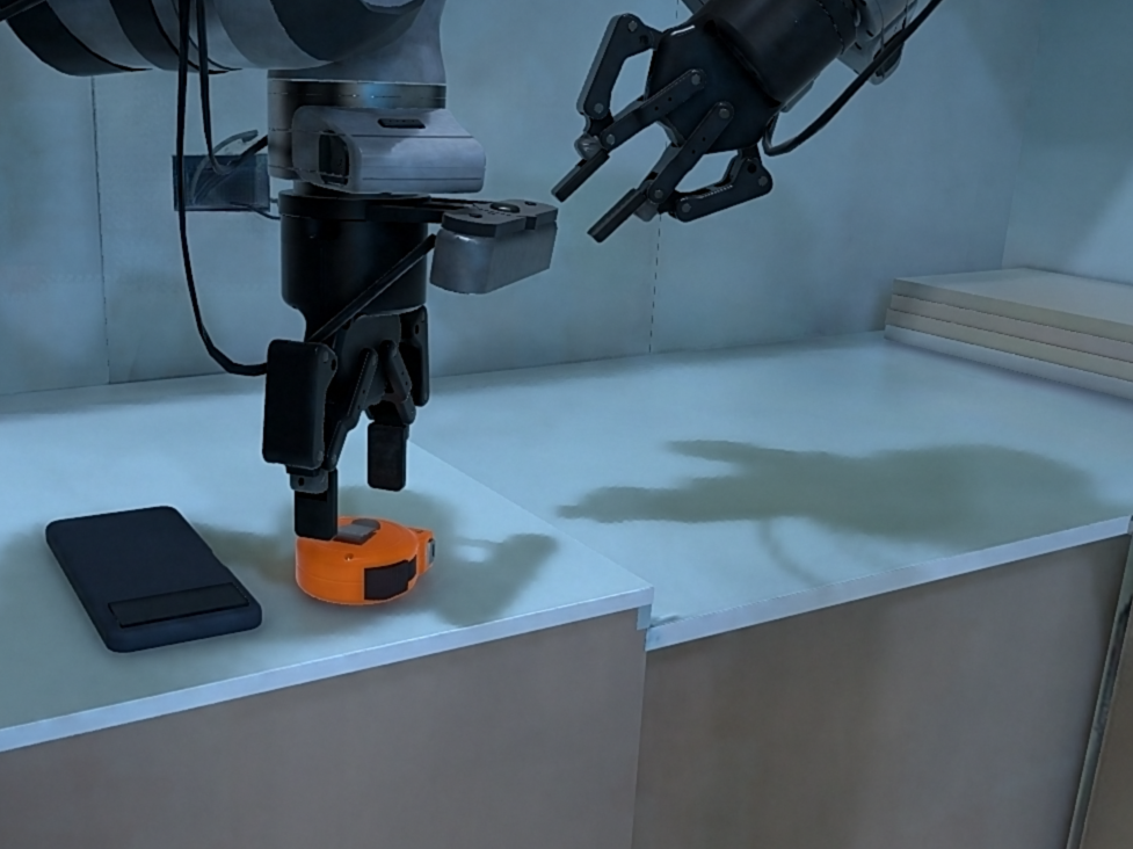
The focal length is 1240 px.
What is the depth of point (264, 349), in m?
1.165
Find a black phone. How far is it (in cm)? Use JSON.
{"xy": [152, 561], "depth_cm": 68.6}
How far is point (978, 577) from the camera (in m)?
0.905
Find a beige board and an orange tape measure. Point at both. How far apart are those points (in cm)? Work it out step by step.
Beige board: pixel (1044, 332), depth ≈ 132.5 cm
Orange tape measure: pixel (360, 571), depth ≈ 65.4 cm
Gap across the image ≈ 71.8 cm
Depth gap = 132.5 - 65.4 = 67.1 cm
Straight-line distance = √(gap across the image² + depth gap²) = √(71.8² + 67.1²) = 98.3 cm
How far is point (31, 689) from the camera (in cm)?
56.8
